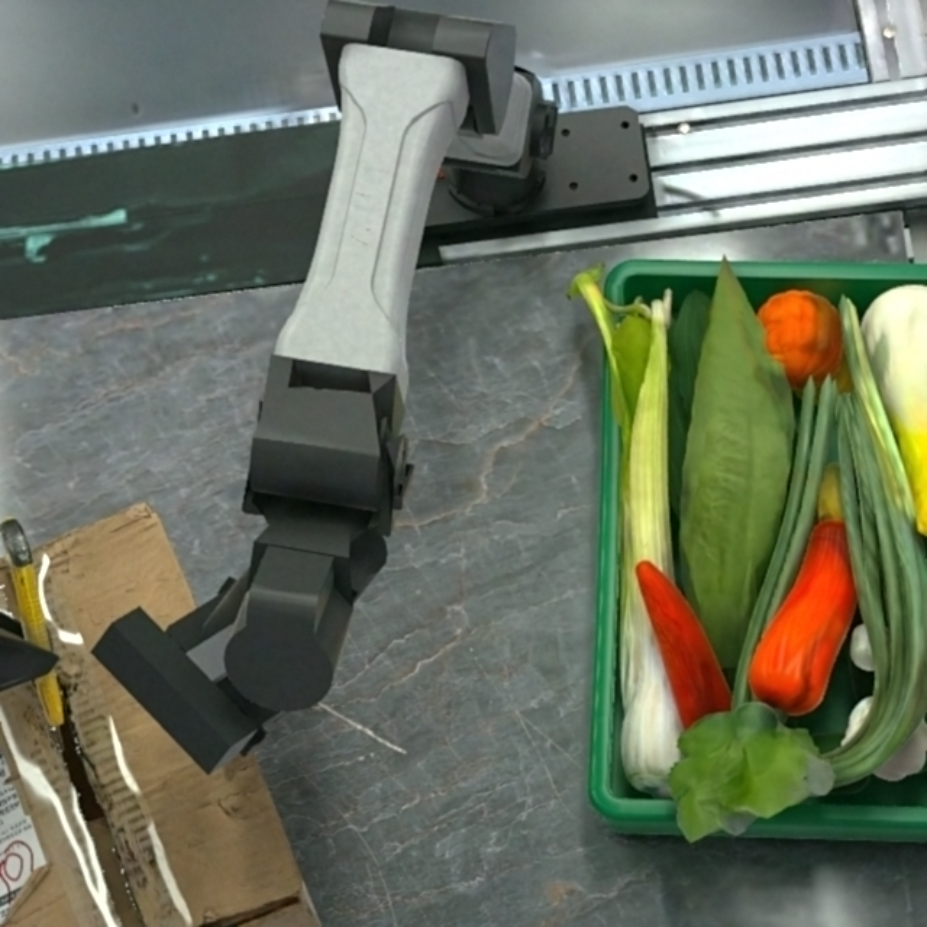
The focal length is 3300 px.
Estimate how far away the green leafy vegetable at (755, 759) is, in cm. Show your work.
Actual size ≈ 8.9 cm
Edges: (673, 798), (809, 734)
Apparent size = √((809 - 673)² + (798 - 734)²) = 150 px
Depth = focal length · actual size / apparent size = 3300 · 8.9 / 150 = 195.8 cm
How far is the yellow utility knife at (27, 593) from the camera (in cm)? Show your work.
Actual size ≈ 7.5 cm
Edges: (9, 517), (41, 647)
Apparent size = √((41 - 9)² + (647 - 517)²) = 134 px
Depth = focal length · actual size / apparent size = 3300 · 7.5 / 134 = 184.7 cm
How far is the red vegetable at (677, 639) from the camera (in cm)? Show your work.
Actual size ≈ 2.9 cm
Edges: (658, 647), (703, 630)
Apparent size = √((703 - 658)² + (647 - 630)²) = 48 px
Depth = focal length · actual size / apparent size = 3300 · 2.9 / 48 = 199.4 cm
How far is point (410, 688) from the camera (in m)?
2.083
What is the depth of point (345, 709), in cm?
208.0
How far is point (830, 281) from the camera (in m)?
2.107
